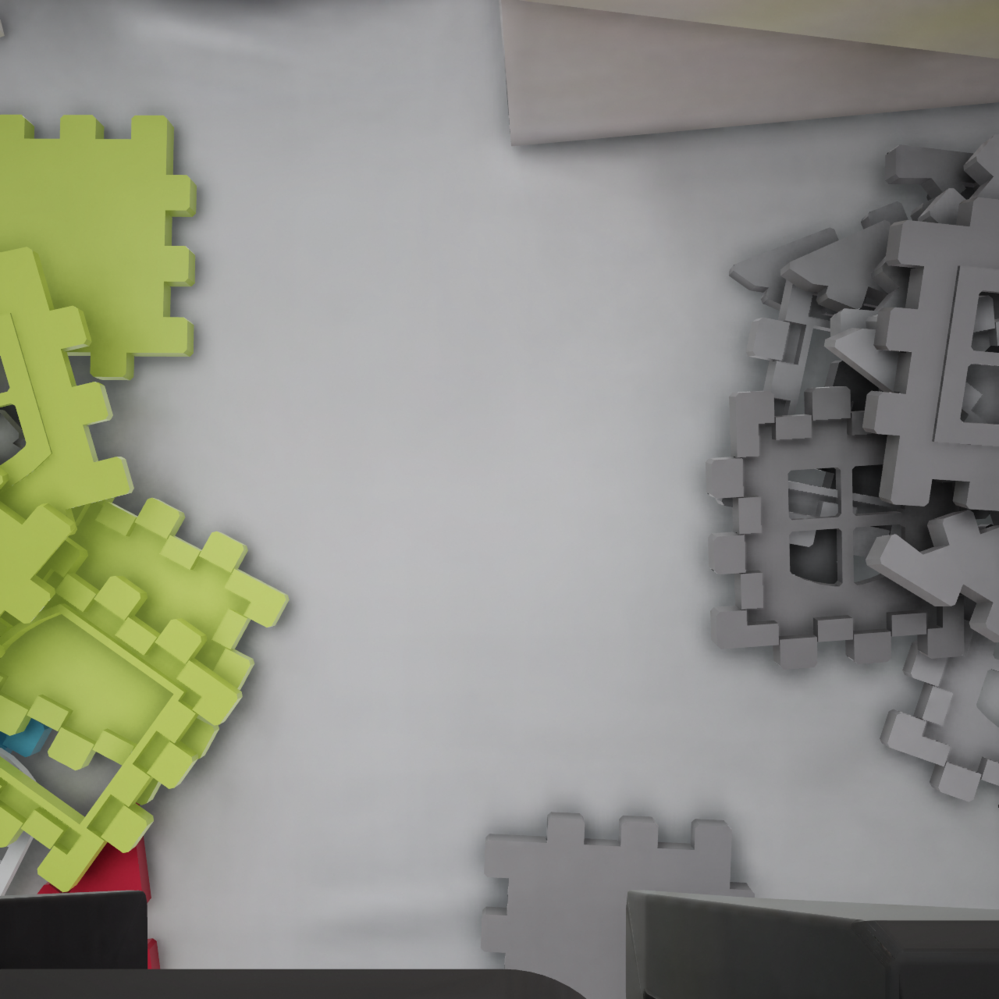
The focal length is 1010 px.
Ignoring sideways offset, the grey gable tile near column 851, row 269 is ahead of the fingertips along the approach axis by 2.6 inches.
The side offset from the fingertips to the grey gable tile near column 851, row 269 works out to 3.1 inches right.
Your fingertips get to the green window tile near column 31, row 327 if you move the hand 2.9 inches left, 3.3 inches up and 2.6 inches forward.
